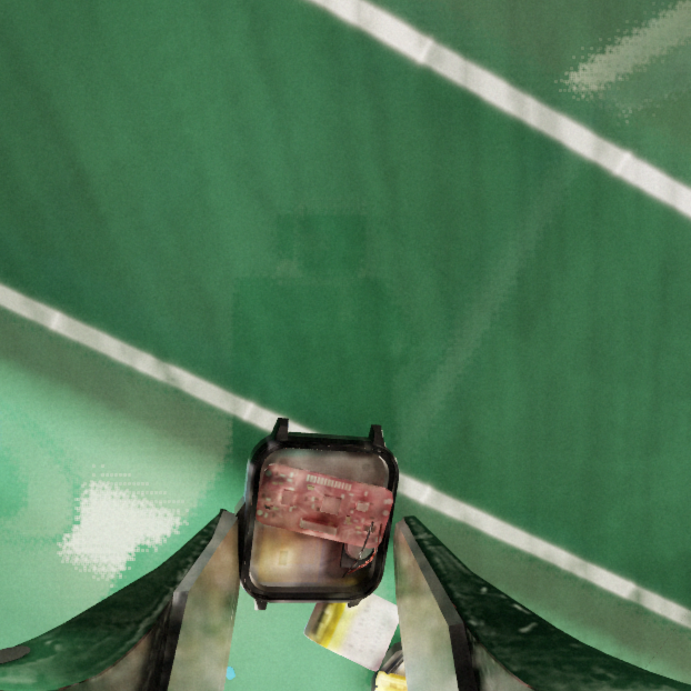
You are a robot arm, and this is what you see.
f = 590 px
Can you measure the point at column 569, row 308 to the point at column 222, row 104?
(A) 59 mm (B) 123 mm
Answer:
(B)
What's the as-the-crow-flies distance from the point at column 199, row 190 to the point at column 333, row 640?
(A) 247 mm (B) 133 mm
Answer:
(B)
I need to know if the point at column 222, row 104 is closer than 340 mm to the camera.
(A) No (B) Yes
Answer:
(B)
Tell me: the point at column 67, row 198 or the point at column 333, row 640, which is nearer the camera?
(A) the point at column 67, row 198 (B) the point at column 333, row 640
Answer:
(B)
